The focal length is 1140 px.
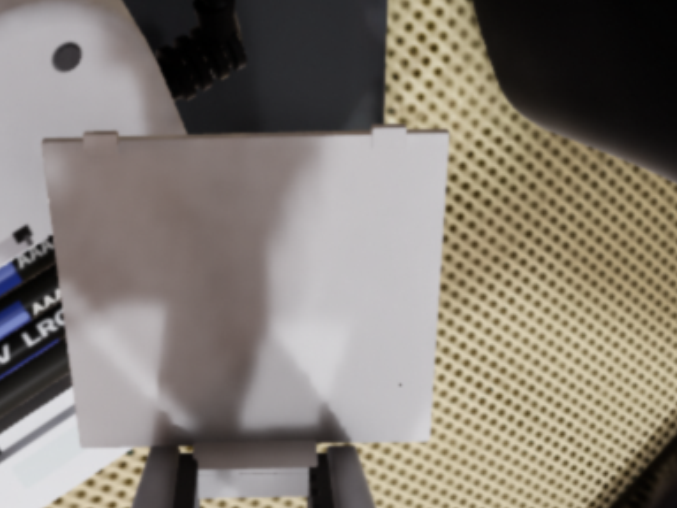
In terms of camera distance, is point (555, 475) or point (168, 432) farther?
point (555, 475)

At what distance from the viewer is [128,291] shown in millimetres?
160

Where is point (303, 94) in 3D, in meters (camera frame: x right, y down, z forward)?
(-0.009, -0.038, 0.275)

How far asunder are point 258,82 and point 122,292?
117 millimetres

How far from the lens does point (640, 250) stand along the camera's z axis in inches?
14.79

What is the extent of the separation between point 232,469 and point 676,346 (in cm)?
26.9

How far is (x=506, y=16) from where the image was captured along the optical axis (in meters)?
0.288

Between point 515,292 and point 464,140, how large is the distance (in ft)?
0.190

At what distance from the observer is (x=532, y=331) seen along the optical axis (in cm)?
36.4

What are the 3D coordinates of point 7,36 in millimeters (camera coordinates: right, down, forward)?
(-51, -34, 174)

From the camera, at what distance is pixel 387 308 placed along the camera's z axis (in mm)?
164

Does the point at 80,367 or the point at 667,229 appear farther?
the point at 667,229

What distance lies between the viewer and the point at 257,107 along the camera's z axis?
0.269m

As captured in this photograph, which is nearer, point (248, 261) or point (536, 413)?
point (248, 261)

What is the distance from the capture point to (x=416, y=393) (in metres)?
0.172

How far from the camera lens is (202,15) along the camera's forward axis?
215 mm

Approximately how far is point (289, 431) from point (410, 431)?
19 millimetres
